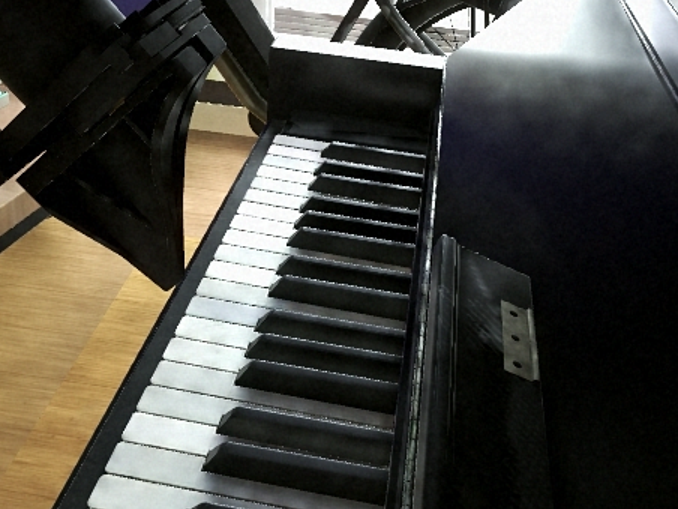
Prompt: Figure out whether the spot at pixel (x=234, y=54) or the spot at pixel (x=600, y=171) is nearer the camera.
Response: spot at pixel (x=600, y=171)

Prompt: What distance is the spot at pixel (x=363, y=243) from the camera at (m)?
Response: 0.627

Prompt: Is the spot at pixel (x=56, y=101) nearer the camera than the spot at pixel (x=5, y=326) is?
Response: Yep.

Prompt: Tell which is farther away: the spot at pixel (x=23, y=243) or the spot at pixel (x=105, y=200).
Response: spot at pixel (x=23, y=243)

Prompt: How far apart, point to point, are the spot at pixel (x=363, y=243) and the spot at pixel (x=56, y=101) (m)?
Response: 0.329

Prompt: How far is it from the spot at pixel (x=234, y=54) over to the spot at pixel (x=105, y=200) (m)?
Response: 1.460

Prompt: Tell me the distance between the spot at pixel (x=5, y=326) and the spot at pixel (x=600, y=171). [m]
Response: 1.518

